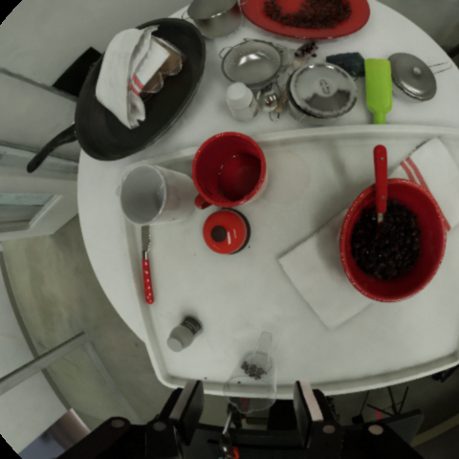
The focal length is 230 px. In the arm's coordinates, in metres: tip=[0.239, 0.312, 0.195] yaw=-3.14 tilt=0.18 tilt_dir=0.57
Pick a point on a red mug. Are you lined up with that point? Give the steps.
Red mug: pixel (231, 183)
Spot straight below the gripper: (277, 276)
Gap right in the picture ≈ -0.070 m
Gap up in the picture ≈ 0.141 m
Picture right, in the arm's axes = (cos(yaw), sin(yaw)) = (cos(-3.14), sin(-3.14)) = (-1.000, -0.002)
Picture up, in the arm's axes = (-sin(yaw), cos(yaw)) = (0.002, -1.000)
Move = gap right · picture right + gap up · picture up = -0.070 · (-1.000, -0.002) + 0.141 · (0.002, -1.000) = (0.070, -0.141) m
Goal = tip + move = (0.239, 0.312) + (0.070, -0.141) = (0.309, 0.171) m
Distance to move = √(0.070² + (-0.141)²) = 0.157 m
Lined up (within 0.02 m)? 0.157 ≥ 0.02, so no
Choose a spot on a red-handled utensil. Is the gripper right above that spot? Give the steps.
Red-handled utensil: pixel (380, 185)
Spot straight below the gripper: (277, 276)
Gap right in the picture ≈ 0.126 m
Gap up in the picture ≈ 0.132 m
Picture right, in the arm's axes = (cos(yaw), sin(yaw)) = (cos(-3.14), sin(-3.14)) = (-1.000, -0.002)
Picture up, in the arm's axes = (-sin(yaw), cos(yaw)) = (0.002, -1.000)
Move = gap right · picture right + gap up · picture up = 0.126 · (-1.000, -0.002) + 0.132 · (0.002, -1.000) = (-0.126, -0.132) m
Goal = tip + move = (0.239, 0.312) + (-0.126, -0.132) = (0.113, 0.180) m
Distance to move = √((-0.126)² + (-0.132)²) = 0.182 m
Lined up (within 0.02 m)? 0.182 ≥ 0.02, so no
